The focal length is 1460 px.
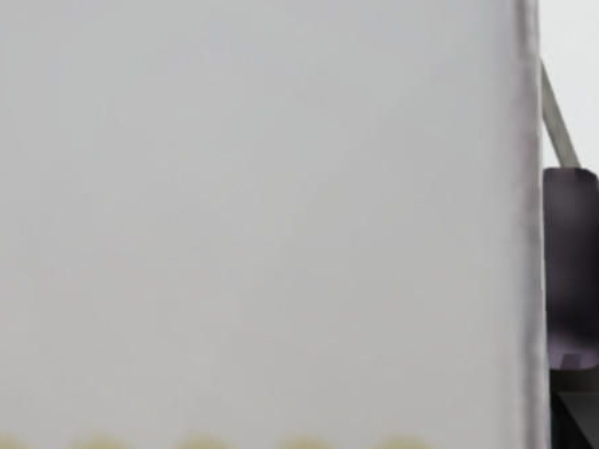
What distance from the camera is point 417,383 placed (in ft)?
0.453

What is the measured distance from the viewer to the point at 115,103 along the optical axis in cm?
13.8

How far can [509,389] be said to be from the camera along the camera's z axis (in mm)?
139

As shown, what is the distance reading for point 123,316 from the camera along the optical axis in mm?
136

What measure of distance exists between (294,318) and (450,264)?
1.6 centimetres

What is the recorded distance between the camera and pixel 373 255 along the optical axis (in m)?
0.139

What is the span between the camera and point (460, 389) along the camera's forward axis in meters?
0.138

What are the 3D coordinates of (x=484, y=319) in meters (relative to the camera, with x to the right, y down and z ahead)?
(0.017, 0.009, 0.139)

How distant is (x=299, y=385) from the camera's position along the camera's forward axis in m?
0.137

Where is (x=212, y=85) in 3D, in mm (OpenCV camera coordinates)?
(-8, -13, 139)

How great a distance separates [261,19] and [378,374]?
0.036m

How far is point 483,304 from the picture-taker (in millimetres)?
140

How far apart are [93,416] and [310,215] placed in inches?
1.09

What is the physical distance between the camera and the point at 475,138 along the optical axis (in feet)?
0.463

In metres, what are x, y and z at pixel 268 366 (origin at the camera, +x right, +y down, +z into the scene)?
(-0.003, 0.013, 0.137)

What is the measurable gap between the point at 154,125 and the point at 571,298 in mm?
44

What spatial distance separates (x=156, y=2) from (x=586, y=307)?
5.1 centimetres

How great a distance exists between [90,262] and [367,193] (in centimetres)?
2.7
